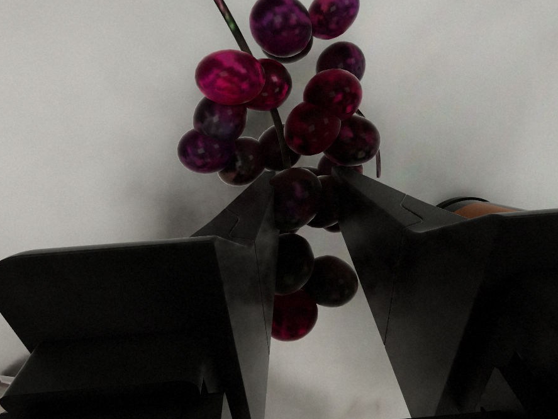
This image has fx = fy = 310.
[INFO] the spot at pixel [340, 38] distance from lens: 15.1 centimetres
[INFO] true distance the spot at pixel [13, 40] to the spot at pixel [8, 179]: 5.6 centimetres
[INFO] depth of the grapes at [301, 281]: 10.1 centimetres
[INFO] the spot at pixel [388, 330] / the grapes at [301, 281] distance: 3.2 centimetres
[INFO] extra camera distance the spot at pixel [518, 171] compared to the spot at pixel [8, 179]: 6.8 centimetres
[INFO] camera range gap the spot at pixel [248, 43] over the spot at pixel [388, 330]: 6.4 centimetres
